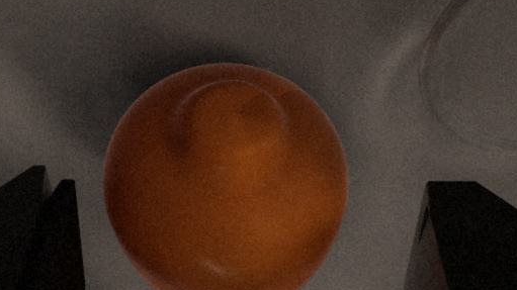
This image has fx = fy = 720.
Estimate the orange vegetable's real width, not how big it looks in the image. Spell it out.

Thirty-one millimetres

Tell me how far into the scene the orange vegetable sits, measured from the camera. Spell it out.

Eighty-one millimetres

